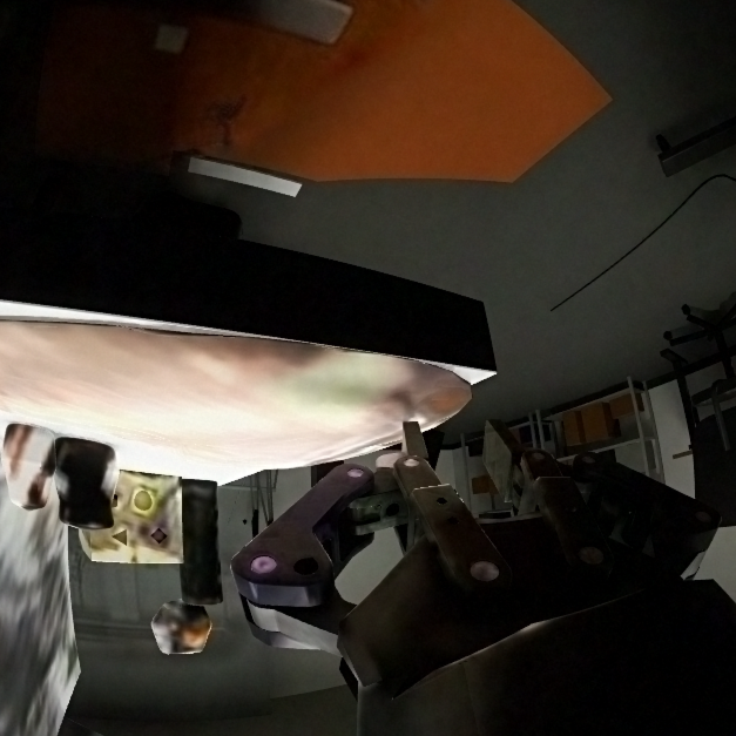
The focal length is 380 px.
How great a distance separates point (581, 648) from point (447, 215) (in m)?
1.03

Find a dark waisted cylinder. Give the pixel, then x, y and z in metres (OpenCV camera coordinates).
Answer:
(83,468), at (-0.208, 0.074, 0.215)

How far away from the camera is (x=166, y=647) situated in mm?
453

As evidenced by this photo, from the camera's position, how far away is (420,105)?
60.6cm

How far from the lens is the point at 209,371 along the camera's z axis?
102 mm

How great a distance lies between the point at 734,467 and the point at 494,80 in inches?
72.82

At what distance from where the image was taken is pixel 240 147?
0.67 meters

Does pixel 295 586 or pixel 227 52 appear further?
pixel 227 52

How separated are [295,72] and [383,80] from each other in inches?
6.33

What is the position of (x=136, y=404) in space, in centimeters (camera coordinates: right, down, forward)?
(-8.8, 1.4, 12.5)

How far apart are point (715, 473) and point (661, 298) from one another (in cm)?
89.5

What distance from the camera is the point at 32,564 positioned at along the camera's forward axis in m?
0.30

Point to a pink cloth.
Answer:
(283, 420)

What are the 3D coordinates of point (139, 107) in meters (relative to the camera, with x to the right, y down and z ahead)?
(-0.448, -0.509, 0.519)

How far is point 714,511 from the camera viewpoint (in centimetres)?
7.3

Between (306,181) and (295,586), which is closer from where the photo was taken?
(295,586)

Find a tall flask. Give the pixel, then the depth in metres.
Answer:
(198, 571), 0.522 metres

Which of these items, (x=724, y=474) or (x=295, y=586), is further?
(x=724, y=474)

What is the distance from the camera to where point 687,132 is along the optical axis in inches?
22.16

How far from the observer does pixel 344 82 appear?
0.55m
